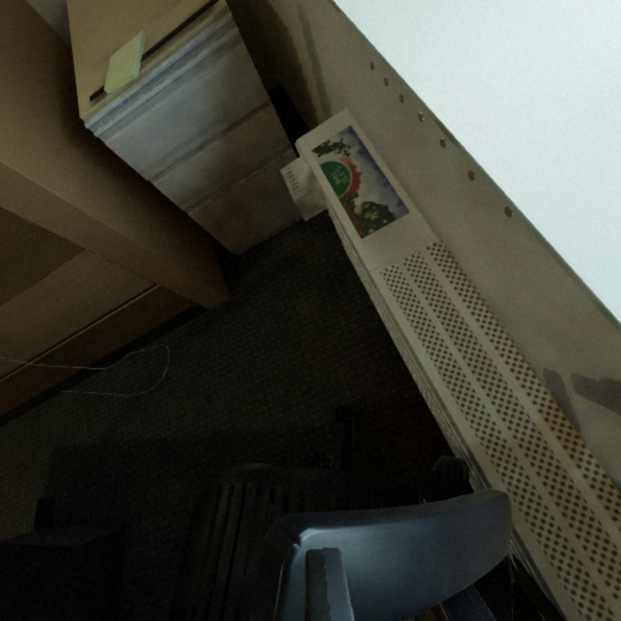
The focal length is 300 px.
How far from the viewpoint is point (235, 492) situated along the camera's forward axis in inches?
20.63

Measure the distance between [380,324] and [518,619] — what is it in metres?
0.748

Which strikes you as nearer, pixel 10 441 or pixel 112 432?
pixel 112 432

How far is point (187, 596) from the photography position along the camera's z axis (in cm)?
50.0

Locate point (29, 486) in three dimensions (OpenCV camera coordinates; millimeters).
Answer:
(-1210, 754, 1223)

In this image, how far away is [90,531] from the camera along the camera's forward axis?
978 millimetres

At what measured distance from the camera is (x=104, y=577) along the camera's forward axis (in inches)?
35.63

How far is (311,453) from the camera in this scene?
910mm

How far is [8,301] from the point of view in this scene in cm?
77.0

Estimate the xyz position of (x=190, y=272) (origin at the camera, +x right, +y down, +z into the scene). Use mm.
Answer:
(-398, -123, 979)

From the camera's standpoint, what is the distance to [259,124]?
793 mm

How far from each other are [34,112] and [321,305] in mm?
876

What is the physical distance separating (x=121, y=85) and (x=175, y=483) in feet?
3.730

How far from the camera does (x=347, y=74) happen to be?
47.7 cm

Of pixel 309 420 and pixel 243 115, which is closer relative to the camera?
pixel 243 115

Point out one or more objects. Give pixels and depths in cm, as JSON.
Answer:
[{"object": "black chair", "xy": [415, 556], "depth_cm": 15.7}]

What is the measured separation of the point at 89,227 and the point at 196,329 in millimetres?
584

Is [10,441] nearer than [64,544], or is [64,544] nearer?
[64,544]
